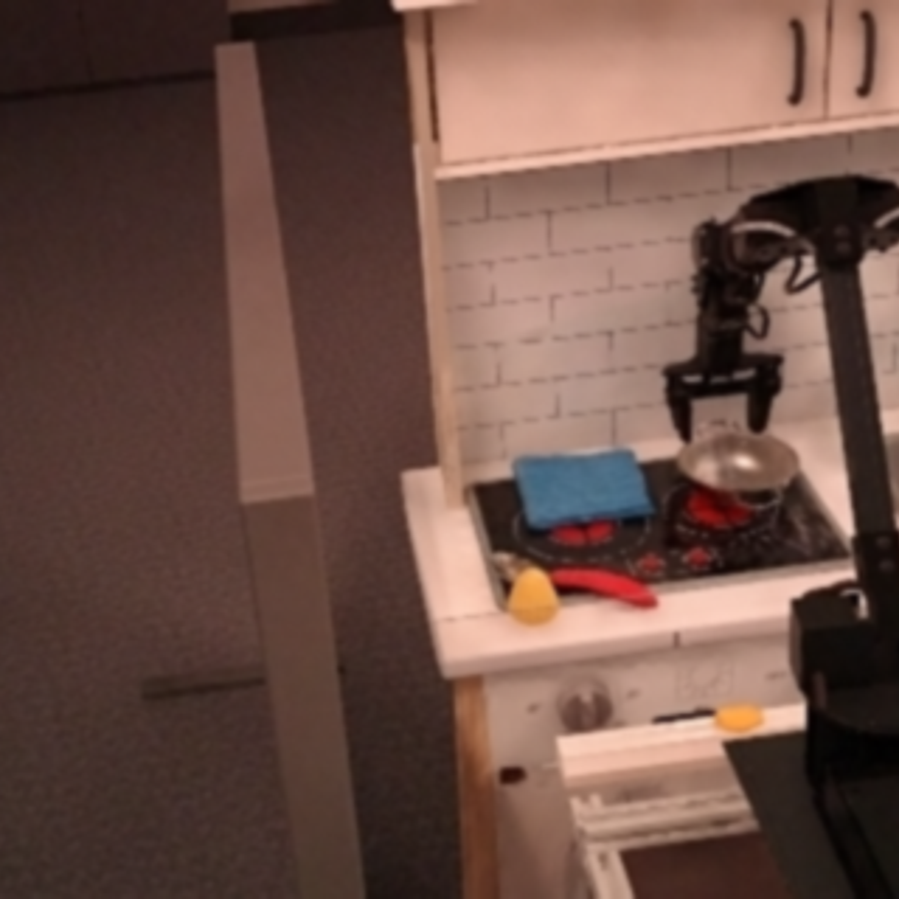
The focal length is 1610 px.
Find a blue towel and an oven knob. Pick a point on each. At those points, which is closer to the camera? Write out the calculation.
Blue towel: pixel (591, 490), depth: about 131.8 cm
Oven knob: pixel (574, 703), depth: about 117.6 cm
Compare the depths: 117.6 < 131.8
Closer: oven knob
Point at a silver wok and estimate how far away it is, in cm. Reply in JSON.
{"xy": [743, 473], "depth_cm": 133.0}
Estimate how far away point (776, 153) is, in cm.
129.4
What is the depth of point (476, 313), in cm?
133.2
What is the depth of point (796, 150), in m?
1.29
